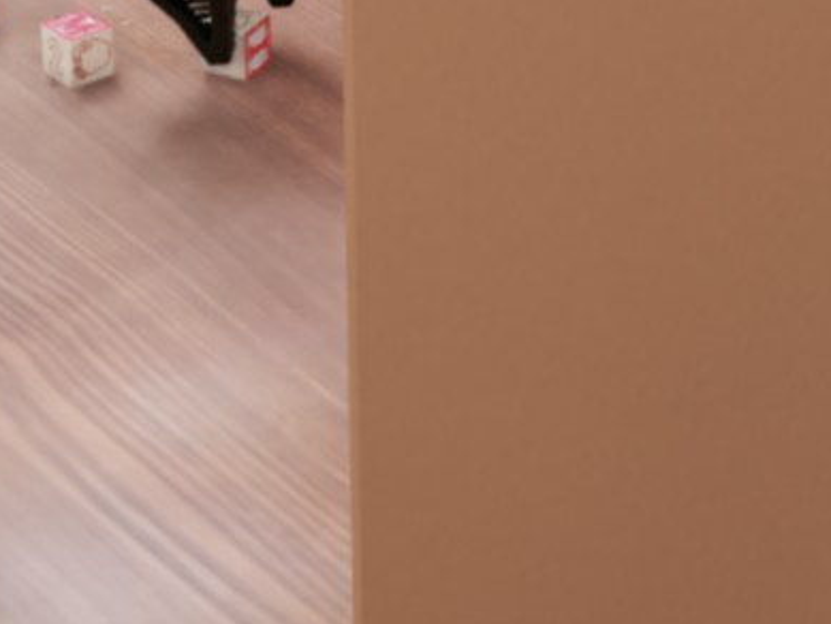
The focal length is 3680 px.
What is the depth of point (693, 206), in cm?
119.9
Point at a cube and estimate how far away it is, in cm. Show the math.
Position in the image: (86, 39)
Edge pixels: (43, 60), (113, 37)
Span in pixels = sqrt((113 - 43)^2 + (60 - 37)^2) = 74 px
True span: about 4.3 cm
Distance from the camera = focal length * true span / span in pixels = 3680 * 4.3 / 74 = 213.8 cm
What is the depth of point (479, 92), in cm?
111.9
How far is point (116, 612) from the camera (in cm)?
163.8
